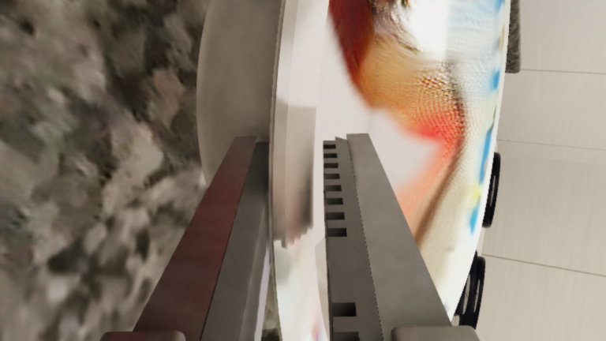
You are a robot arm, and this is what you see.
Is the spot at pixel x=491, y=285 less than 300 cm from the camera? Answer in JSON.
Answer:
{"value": true}
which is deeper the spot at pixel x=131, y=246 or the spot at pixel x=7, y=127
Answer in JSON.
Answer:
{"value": "spot at pixel x=131, y=246"}
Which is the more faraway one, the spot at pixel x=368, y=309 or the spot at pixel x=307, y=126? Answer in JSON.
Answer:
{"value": "spot at pixel x=307, y=126"}
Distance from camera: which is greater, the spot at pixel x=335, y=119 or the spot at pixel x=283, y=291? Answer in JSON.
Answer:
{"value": "spot at pixel x=335, y=119"}
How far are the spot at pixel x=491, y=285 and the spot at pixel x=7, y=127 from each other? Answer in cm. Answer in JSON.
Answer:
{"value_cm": 168.0}
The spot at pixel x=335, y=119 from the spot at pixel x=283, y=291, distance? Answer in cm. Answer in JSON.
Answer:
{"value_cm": 11.2}
